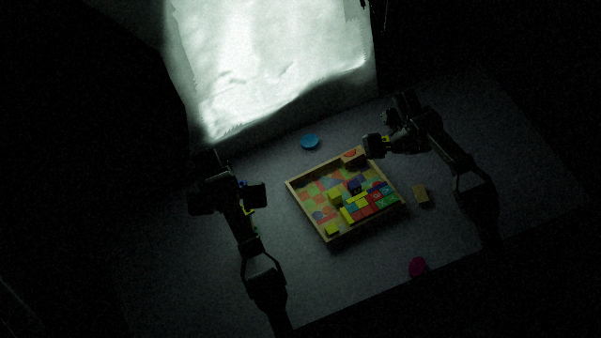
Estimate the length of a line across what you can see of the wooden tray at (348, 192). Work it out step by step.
Physical size ~ 24.0 cm
Edges: (304, 215), (384, 175)
Size in the image = sqrt((384 - 304)**2 + (215 - 175)**2) = 89 px
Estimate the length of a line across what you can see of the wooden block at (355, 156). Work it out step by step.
Physical size ~ 6.7 cm
Edges: (341, 164), (363, 153)
Size in the image = sqrt((363 - 341)**2 + (164 - 153)**2) = 25 px
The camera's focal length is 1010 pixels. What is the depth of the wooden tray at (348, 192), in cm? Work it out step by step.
Distance from the camera = focal length * physical size / size in the image = 1010 * 24.0 / 89 = 272.4 cm
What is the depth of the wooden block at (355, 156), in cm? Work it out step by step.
Distance from the camera = focal length * physical size / size in the image = 1010 * 6.7 / 25 = 270.7 cm
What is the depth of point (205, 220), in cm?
267.6
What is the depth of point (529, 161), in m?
2.662
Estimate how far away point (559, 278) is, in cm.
283.9
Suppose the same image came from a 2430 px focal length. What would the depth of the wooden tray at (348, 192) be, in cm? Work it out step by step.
Distance from the camera = focal length * physical size / size in the image = 2430 * 24.0 / 89 = 655.3 cm
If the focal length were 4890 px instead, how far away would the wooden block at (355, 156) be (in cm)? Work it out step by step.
Distance from the camera = focal length * physical size / size in the image = 4890 * 6.7 / 25 = 1310.5 cm
